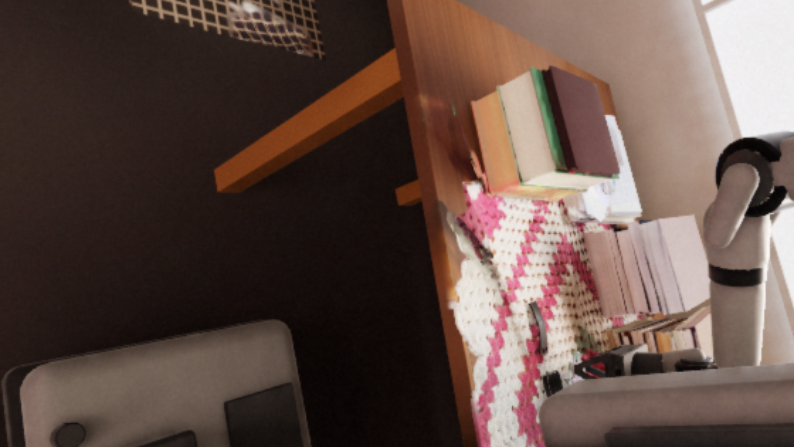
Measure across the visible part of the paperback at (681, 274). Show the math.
True span ≈ 17.1 cm
Endpoints: (666, 218), (690, 309)
Span in the image = √((690 - 666)² + (309 - 218)²) = 94 px
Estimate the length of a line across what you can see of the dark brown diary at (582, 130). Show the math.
True span ≈ 17.2 cm
Endpoints: (566, 71), (595, 175)
Span in the image = √((595 - 566)² + (175 - 71)²) = 108 px
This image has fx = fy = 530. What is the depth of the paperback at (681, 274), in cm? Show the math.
Distance from the camera = focal length · true span / span in the image = 530 · 17.1 / 94 = 96.4 cm
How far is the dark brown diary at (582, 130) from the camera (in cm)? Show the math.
Distance from the camera = focal length · true span / span in the image = 530 · 17.2 / 108 = 84.4 cm
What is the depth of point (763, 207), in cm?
57.3
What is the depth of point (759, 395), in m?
0.390
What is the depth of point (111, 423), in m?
0.876
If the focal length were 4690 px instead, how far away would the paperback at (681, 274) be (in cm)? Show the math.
Distance from the camera = focal length · true span / span in the image = 4690 · 17.1 / 94 = 853.2 cm
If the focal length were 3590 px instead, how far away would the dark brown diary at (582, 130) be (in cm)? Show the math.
Distance from the camera = focal length · true span / span in the image = 3590 · 17.2 / 108 = 571.7 cm
